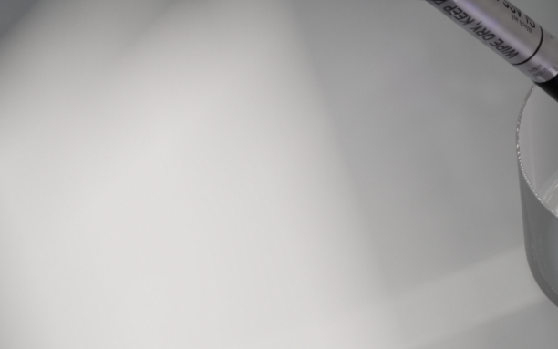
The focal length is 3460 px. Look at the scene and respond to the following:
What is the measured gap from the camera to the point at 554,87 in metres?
1.12

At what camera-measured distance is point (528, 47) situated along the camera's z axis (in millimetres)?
1103

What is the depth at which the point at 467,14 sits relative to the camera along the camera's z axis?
1085mm

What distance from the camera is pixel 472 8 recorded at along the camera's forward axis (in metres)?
1.08
